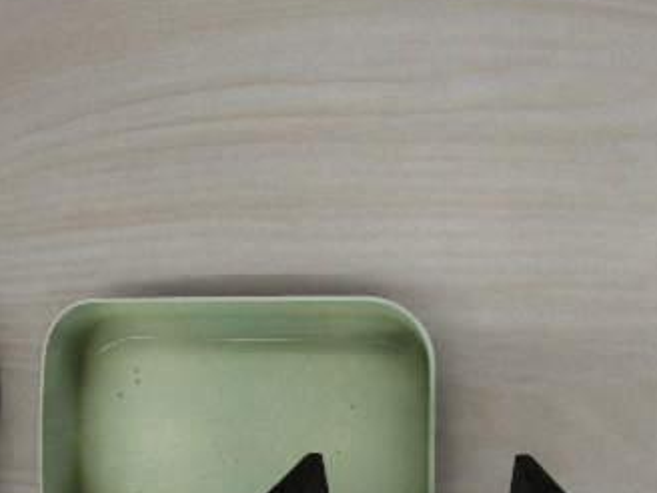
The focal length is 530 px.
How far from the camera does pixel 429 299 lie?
160 mm

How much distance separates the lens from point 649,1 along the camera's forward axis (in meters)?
0.181

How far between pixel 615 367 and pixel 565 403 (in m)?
0.020

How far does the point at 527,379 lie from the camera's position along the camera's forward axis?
5.80 inches

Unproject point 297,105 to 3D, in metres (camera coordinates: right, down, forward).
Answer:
(-0.012, -0.051, 0.189)

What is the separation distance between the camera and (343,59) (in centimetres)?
19.2

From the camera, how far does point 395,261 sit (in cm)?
16.5

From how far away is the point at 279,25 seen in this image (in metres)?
0.203

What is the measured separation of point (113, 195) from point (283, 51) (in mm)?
84

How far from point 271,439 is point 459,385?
6.0 cm

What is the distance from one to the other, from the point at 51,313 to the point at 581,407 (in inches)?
7.47

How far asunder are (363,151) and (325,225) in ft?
0.095

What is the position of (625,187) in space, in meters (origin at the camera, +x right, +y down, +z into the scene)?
(0.099, -0.023, 0.159)

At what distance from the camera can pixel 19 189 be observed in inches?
8.08

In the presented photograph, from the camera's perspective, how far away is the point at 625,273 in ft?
0.495

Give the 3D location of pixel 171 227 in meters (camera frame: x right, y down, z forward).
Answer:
(-0.056, -0.008, 0.184)

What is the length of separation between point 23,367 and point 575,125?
22.3cm

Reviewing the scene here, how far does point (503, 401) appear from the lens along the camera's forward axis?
147mm
